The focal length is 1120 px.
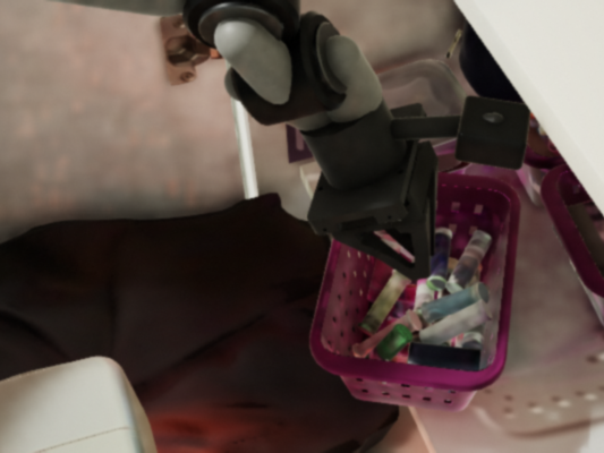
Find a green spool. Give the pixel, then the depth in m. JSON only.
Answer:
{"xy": [398, 343], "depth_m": 0.814}

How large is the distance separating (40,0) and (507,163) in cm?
35.3

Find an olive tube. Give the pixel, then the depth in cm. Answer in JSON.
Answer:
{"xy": [372, 325], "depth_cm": 85.8}

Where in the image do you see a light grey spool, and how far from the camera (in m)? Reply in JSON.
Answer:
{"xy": [453, 321], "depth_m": 0.812}

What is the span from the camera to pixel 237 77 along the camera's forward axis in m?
0.638

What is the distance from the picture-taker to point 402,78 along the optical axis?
3.078ft

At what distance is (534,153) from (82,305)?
37.3 cm

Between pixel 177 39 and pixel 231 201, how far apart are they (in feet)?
0.626

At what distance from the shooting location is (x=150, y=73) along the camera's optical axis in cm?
87.1

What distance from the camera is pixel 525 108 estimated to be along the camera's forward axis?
2.263 ft

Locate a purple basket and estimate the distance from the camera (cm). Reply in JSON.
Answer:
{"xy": [558, 189], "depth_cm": 87.0}

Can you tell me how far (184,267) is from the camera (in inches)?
35.79

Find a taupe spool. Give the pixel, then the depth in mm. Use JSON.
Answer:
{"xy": [477, 246], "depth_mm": 869}

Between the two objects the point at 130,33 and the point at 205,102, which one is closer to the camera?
the point at 130,33

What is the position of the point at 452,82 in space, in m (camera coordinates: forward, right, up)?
(0.926, 0.125, 0.120)

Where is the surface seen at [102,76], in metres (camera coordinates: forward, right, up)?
(0.859, -0.152, 0.115)

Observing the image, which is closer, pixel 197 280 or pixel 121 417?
pixel 121 417

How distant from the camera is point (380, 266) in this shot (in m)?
0.877

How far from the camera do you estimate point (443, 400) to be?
808mm

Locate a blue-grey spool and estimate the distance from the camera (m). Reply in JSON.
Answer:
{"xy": [470, 293], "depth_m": 0.820}

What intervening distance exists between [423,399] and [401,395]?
2.5cm

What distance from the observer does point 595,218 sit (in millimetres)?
856

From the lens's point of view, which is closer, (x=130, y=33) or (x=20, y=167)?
(x=130, y=33)
